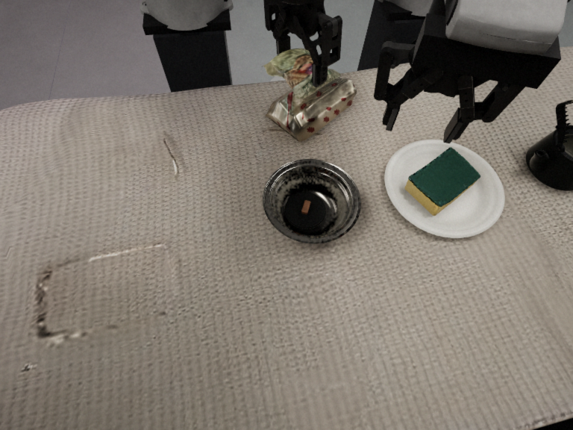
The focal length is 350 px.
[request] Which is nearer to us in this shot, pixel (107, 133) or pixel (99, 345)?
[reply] pixel (99, 345)
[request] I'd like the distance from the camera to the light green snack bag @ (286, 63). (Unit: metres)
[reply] 0.528
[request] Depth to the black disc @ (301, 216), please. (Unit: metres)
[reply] 0.493
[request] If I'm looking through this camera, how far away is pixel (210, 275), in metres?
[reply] 0.465
